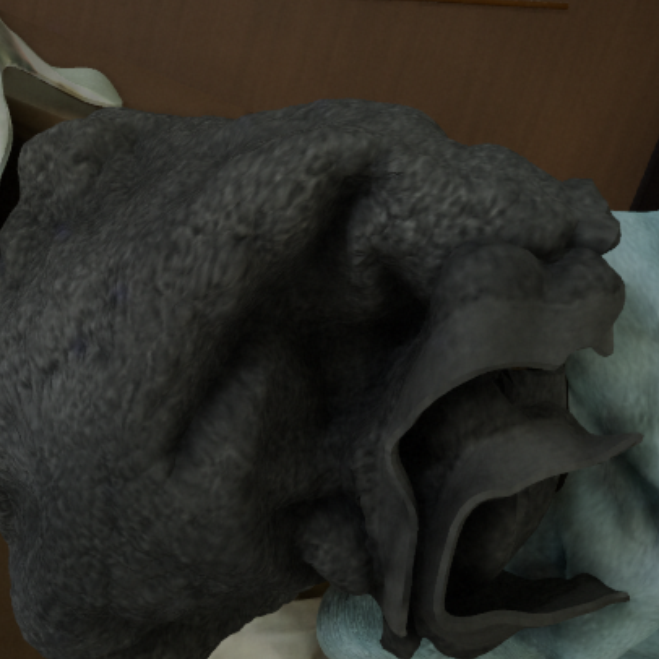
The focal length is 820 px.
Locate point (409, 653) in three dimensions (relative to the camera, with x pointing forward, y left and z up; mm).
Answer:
(230, -22, -91)

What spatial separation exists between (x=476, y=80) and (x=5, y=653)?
2.470 feet

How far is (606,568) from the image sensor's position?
27.1 centimetres

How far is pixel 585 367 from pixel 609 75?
0.78m

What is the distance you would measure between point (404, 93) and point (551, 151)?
0.611ft

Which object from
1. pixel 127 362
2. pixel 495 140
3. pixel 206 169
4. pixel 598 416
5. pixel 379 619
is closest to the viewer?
pixel 127 362

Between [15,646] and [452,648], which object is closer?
[452,648]

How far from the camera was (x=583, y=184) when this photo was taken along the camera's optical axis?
0.22 m

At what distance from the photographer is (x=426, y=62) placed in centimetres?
94.1

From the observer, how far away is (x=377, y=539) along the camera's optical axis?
0.711 feet

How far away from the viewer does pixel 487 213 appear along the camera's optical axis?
19.5 cm

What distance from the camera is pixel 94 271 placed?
0.20m

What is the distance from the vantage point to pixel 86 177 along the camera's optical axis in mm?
230

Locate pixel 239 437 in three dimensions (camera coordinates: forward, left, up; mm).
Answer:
(196, 22, -26)

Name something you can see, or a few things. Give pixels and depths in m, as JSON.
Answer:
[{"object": "dark gray cloth", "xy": [343, 328], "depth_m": 0.232}]

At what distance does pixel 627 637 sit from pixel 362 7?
79.9 centimetres

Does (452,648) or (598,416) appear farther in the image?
(598,416)

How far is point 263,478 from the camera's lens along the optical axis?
0.20 meters
